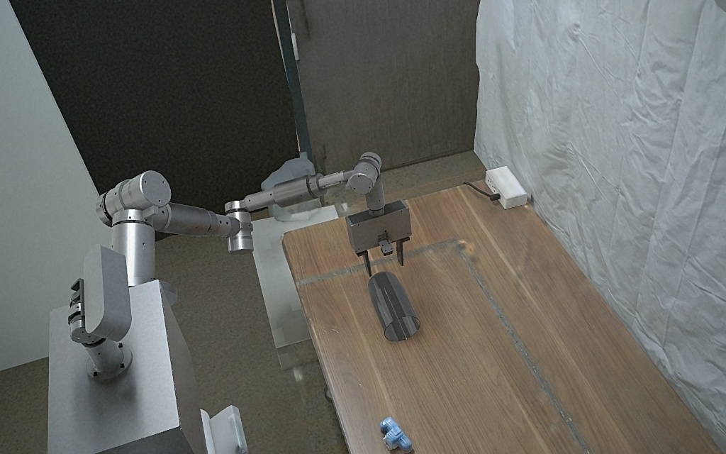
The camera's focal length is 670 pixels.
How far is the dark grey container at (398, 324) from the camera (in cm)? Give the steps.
True size ≈ 18.4 cm
Edges: (378, 272), (406, 338)
Size in pixels = √((406 - 378)² + (338 - 272)²) = 72 px
Depth = focal length · true size / size in pixels = 670 · 18.4 / 72 = 171.2 cm
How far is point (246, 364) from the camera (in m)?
2.731
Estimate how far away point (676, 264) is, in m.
1.409
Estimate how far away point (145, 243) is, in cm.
126.5
